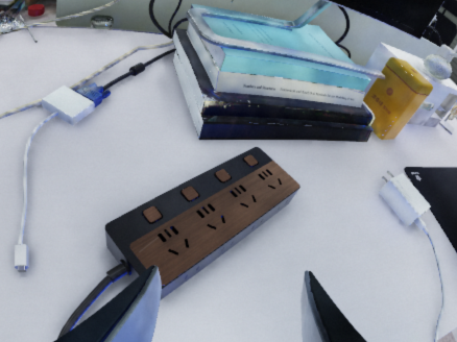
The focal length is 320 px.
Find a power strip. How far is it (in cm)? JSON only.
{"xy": [182, 247], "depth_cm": 23.8}
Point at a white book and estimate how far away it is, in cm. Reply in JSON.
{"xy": [242, 80], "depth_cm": 37.2}
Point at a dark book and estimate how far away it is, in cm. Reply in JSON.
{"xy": [342, 132], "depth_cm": 47.2}
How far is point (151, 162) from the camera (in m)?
0.319
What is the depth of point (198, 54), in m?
0.405
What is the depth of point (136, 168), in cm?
30.6
